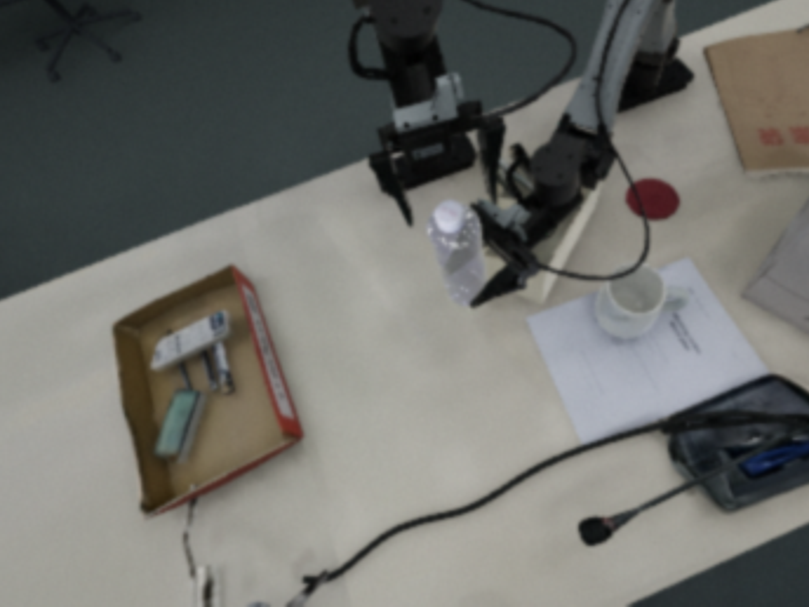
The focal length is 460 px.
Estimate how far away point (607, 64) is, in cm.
56.5
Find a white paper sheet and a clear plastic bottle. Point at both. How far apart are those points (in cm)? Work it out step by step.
White paper sheet: pixel (659, 382), depth ≈ 69.0 cm
Clear plastic bottle: pixel (466, 267), depth ≈ 51.6 cm
Offset in the image plane ≈ 34.3 cm
Depth offset = 69.0 - 51.6 = 17.4 cm
Total distance = √(offset in the image plane² + depth offset²) = √(34.3² + 17.4²) = 38.5 cm
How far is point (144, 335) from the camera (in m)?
0.848
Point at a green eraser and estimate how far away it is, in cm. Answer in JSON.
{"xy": [175, 434], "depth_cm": 72.0}
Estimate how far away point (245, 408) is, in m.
0.758
